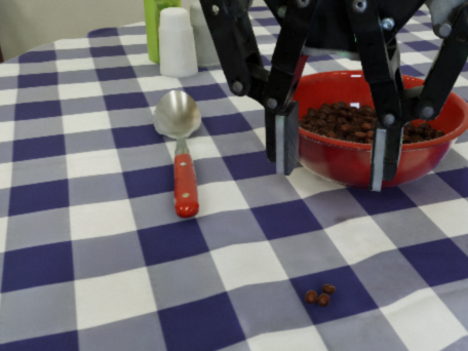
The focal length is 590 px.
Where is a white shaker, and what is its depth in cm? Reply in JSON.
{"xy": [179, 26], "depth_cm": 64.4}
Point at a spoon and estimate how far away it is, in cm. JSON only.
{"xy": [187, 117], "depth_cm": 55.0}
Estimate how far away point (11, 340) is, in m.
0.31
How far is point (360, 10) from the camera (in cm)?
25.4
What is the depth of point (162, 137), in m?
0.53
